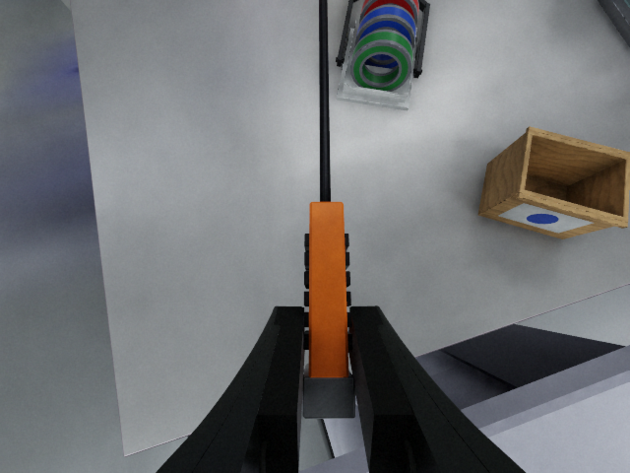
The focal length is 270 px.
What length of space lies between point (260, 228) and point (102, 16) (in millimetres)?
266

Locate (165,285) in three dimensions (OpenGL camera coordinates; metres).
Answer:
(-0.109, -0.036, -0.196)

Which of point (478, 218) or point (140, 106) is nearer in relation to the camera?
point (478, 218)

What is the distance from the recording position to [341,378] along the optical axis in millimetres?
92

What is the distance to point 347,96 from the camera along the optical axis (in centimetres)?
22.8

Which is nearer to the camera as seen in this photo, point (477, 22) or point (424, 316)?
point (424, 316)

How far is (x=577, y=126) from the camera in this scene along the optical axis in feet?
0.738

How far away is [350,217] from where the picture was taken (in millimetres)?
207

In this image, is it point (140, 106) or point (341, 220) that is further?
point (140, 106)

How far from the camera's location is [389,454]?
0.217 feet

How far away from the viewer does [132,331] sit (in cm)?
18.8

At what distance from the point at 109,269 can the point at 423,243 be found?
235mm

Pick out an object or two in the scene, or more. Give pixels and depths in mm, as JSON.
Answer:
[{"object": "tray", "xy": [400, 96], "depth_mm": 220}, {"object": "box", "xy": [528, 198], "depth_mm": 163}, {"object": "green ring", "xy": [390, 41], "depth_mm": 185}]

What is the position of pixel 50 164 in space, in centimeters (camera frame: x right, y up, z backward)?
(-109.5, 30.0, -110.9)

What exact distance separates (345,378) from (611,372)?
292 mm

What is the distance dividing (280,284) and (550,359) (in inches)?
17.67

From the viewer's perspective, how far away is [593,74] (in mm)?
237

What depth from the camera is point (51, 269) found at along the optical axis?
3.294ft
